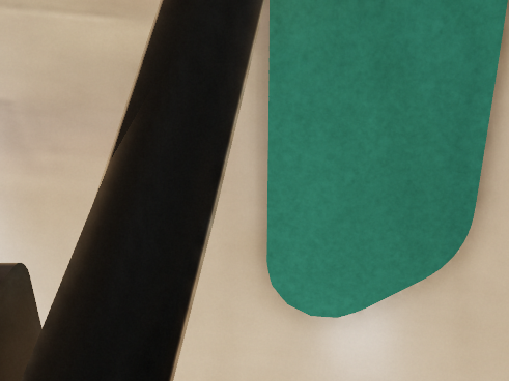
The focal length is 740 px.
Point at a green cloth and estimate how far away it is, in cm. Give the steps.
Position in the image: (335, 149)
Edge pixels: (267, 157), (482, 159)
Apparent size = √((482 - 267)² + (159 - 157)²) = 215 px
Actual size ≈ 6.5 cm
Distance from the camera = focal length × actual size / apparent size = 740 × 6.5 / 215 = 22.4 cm
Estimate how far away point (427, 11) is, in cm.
20.2
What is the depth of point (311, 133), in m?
0.219
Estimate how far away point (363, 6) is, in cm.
20.1
